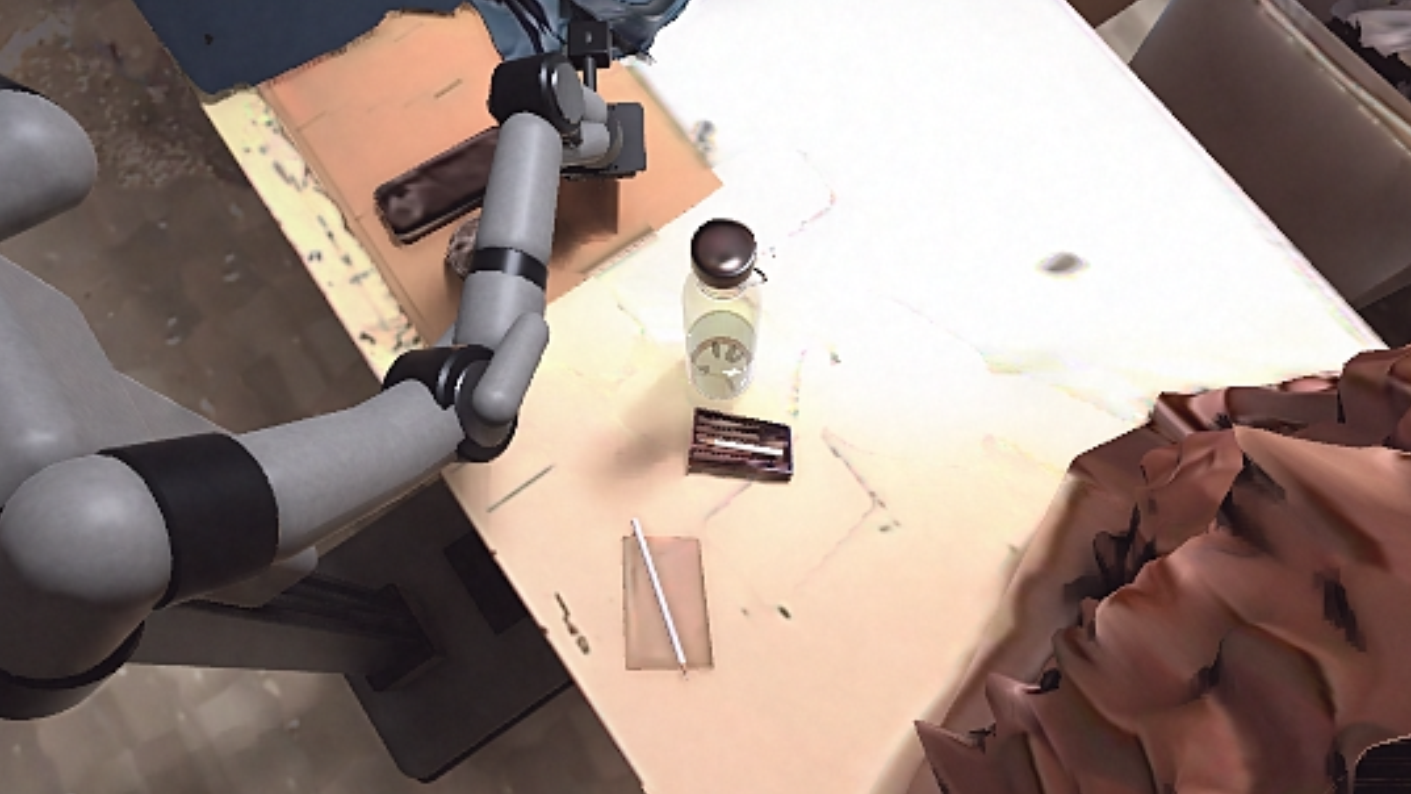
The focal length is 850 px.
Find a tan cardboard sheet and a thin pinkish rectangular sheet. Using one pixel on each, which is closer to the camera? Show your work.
Tan cardboard sheet: pixel (361, 101), depth ≈ 101.6 cm
Thin pinkish rectangular sheet: pixel (684, 603), depth ≈ 88.6 cm
Compare the depths: 88.6 < 101.6
Answer: thin pinkish rectangular sheet
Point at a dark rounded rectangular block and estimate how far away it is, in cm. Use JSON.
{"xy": [453, 172], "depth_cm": 97.6}
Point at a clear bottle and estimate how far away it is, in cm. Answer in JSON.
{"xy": [713, 372], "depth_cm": 84.2}
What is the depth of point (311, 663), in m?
1.234
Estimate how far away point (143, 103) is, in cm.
208.1
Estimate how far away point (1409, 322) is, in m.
1.851
